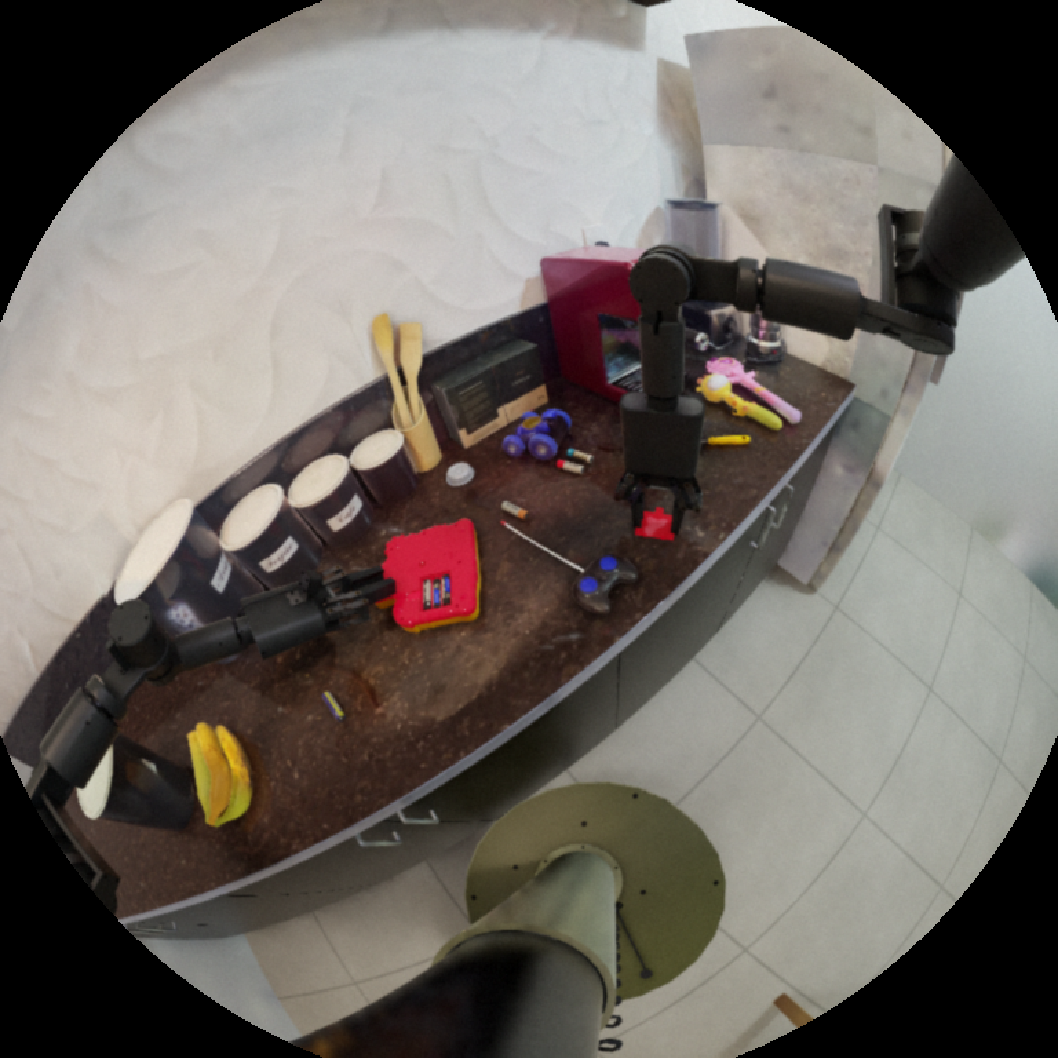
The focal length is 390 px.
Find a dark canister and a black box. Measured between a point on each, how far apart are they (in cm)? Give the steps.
Dark canister: at (386, 486), depth: about 67.7 cm
Black box: at (464, 401), depth: about 71.6 cm
Difference in the image plane: about 21.6 cm
Depth difference = 71.6 - 67.7 = 3.9 cm
Distance = sqrt(difference in the image plane^2 + depth difference^2) = sqrt(21.6^2 + 3.9^2) = 21.9 cm
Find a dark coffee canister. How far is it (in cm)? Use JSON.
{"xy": [343, 525], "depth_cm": 63.6}
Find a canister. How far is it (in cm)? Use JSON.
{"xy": [174, 783], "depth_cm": 34.0}
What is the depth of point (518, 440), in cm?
70.1
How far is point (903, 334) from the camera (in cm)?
20.8
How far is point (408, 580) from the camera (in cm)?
54.7
